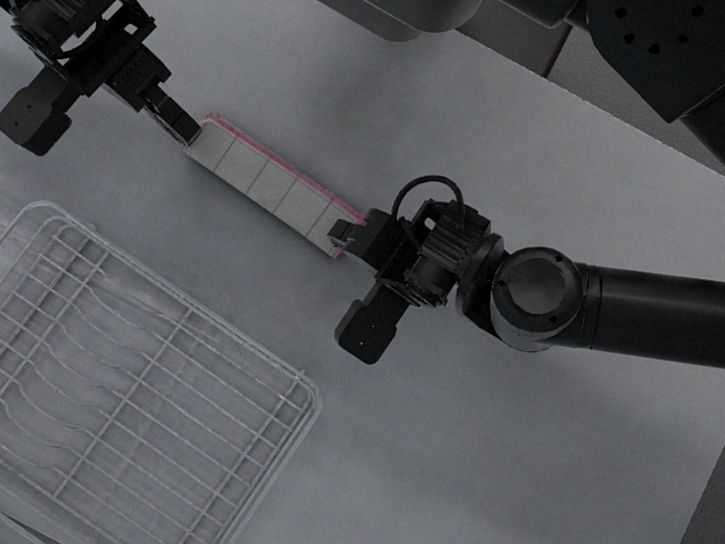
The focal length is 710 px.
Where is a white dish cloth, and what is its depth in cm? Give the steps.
Pixel: (241, 170)
Opposite edges: (258, 203), (287, 162)
Size in the image = sqrt((287 - 258)^2 + (203 - 162)^2) = 50 px
Physical size ≈ 6.3 cm
Distance from the camera = focal length * physical size / size in the image = 710 * 6.3 / 50 = 89.5 cm
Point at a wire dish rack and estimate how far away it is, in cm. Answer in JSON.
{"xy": [86, 232], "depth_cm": 84.2}
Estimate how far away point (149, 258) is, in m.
0.893
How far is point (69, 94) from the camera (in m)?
0.661
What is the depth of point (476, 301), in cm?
70.9
